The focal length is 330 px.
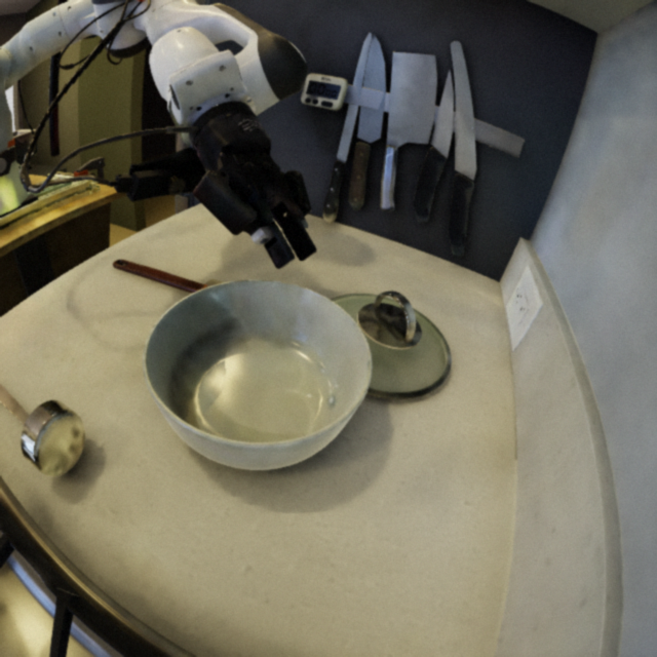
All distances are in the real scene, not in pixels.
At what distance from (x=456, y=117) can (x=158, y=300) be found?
53.0 cm

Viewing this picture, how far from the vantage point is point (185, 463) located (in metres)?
0.224

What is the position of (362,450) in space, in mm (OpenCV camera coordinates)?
(29, 103, 264)

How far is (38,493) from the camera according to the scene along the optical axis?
16.2 cm

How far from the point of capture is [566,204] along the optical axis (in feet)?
1.230

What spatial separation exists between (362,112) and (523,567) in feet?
2.132

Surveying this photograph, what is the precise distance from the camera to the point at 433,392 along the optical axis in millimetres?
329

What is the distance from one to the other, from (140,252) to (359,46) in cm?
51.5

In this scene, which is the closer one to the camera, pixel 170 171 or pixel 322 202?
pixel 170 171

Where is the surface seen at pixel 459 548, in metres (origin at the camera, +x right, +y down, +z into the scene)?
(0.102, 0.172, 0.201)

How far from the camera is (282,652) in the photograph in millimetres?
131

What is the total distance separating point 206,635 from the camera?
13.0cm

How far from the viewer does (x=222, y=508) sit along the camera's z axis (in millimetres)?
203

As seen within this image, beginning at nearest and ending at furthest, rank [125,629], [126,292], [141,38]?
1. [125,629]
2. [126,292]
3. [141,38]

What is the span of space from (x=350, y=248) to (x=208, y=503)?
1.501 ft

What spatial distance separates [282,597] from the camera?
0.530 ft

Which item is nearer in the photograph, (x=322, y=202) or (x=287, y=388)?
(x=287, y=388)
